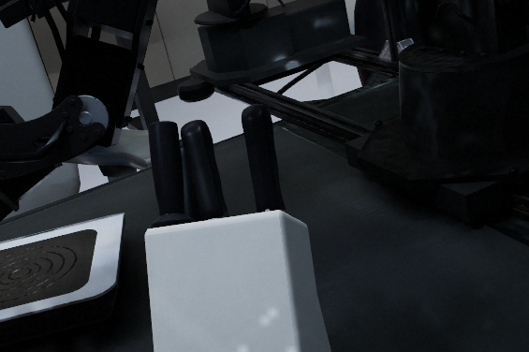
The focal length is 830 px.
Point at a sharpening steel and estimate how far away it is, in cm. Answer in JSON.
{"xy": [171, 168], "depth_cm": 41.4}
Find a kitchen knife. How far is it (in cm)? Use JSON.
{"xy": [210, 182], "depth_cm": 41.2}
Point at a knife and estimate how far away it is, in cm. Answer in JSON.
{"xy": [266, 168], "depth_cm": 40.5}
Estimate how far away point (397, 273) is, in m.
0.60
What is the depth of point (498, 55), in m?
0.64
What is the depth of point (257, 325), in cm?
39.1
